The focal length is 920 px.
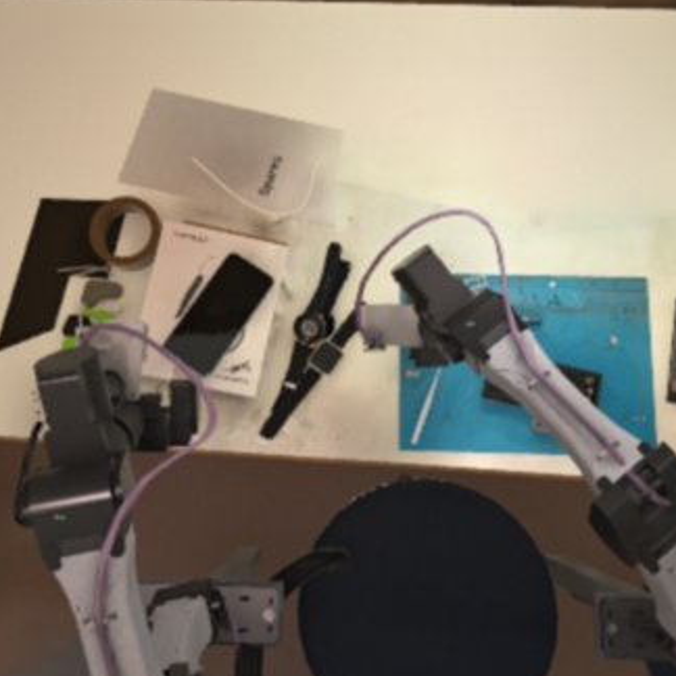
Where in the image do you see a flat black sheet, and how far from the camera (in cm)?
[40,295], 130.5 cm

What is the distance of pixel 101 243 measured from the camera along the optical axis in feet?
4.190

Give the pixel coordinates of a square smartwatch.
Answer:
(332, 355)

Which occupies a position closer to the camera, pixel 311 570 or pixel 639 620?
pixel 639 620

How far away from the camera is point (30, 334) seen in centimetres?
129.8

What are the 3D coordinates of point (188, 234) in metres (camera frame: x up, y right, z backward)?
(0.144, -0.209, -1.269)

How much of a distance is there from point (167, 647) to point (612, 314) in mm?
741

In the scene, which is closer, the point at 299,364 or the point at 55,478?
the point at 55,478

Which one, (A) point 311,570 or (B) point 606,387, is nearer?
(B) point 606,387

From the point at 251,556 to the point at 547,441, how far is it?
71.2cm

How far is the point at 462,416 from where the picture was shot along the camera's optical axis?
4.222ft

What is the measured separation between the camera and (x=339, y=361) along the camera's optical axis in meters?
1.286

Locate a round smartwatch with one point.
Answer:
(307, 320)

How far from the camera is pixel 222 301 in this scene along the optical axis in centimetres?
124.2

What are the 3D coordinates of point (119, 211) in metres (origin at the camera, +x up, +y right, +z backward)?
(0.182, -0.315, -1.304)

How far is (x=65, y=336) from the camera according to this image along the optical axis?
1290 mm

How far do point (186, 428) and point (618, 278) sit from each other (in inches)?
27.16

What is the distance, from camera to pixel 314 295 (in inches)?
50.94

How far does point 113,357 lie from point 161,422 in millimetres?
81

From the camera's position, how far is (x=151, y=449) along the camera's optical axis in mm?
923
